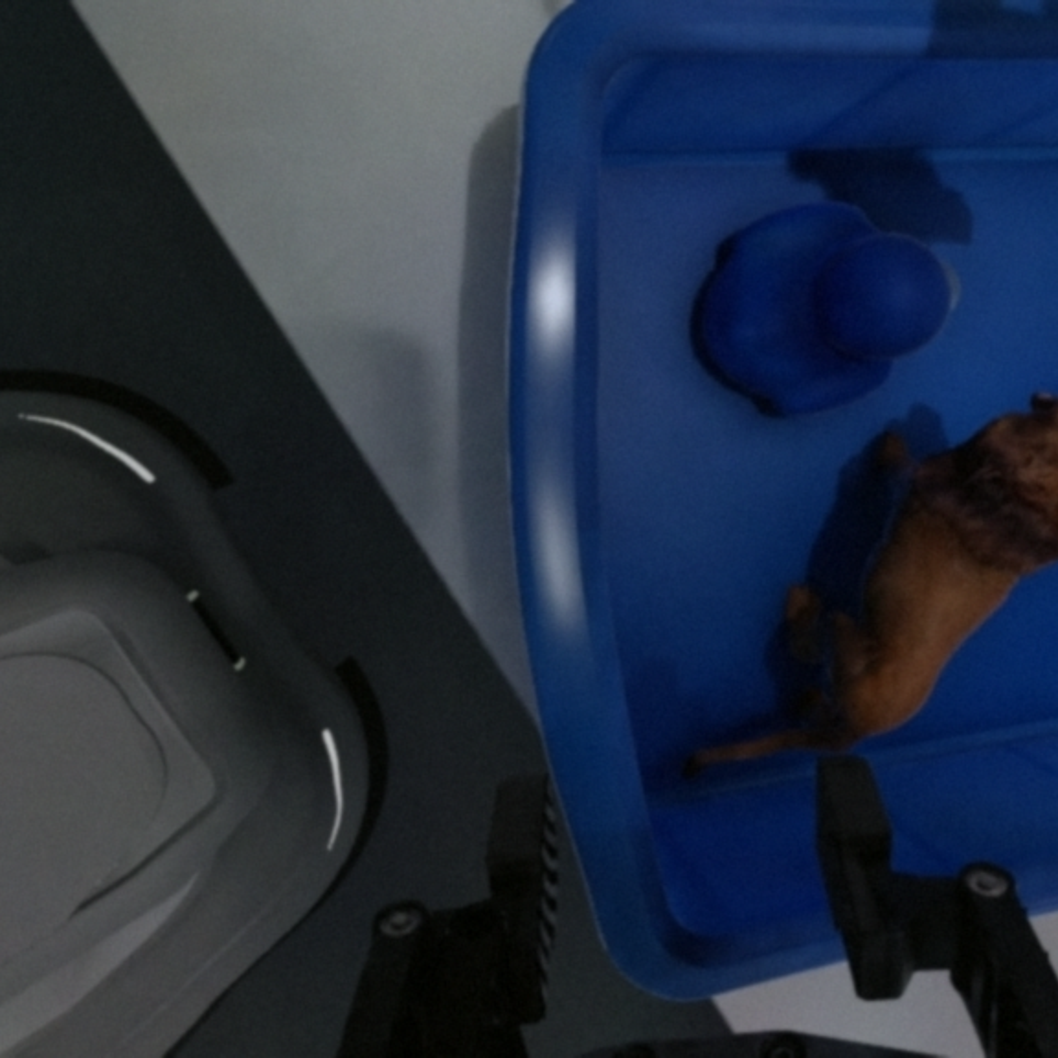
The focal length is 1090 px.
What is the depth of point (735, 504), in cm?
26.6
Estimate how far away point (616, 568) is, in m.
0.26
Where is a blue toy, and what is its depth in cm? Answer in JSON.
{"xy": [855, 311], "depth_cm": 22.8}
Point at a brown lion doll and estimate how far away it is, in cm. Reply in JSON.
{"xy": [922, 599], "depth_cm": 22.9}
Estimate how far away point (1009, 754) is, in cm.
28.0
